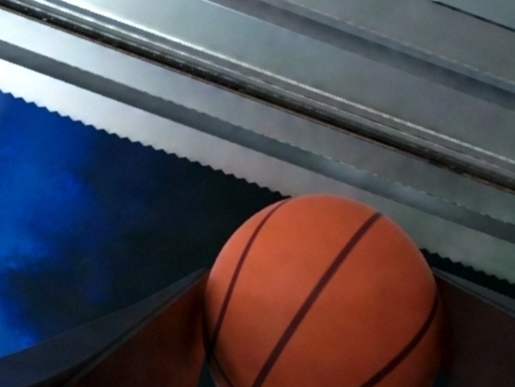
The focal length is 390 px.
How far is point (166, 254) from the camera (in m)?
0.196
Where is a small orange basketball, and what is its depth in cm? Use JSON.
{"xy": [328, 277], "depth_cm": 8.2}
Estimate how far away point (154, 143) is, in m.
0.197
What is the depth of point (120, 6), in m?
0.123
